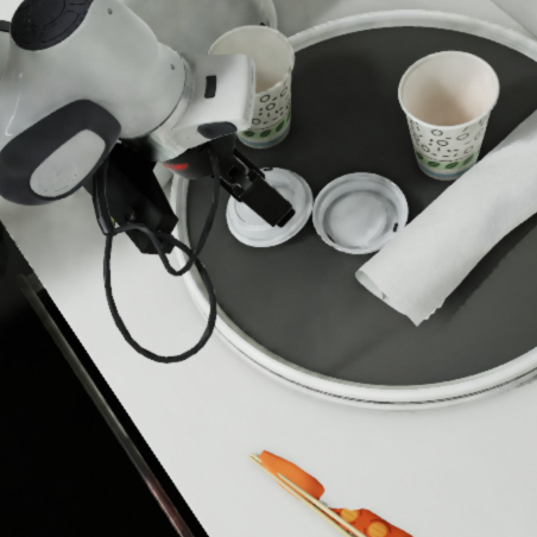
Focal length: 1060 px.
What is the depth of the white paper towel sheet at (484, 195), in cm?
98.7
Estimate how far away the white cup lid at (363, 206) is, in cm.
108.4
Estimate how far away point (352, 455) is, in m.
0.973
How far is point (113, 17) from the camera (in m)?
0.802
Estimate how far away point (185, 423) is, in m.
1.023
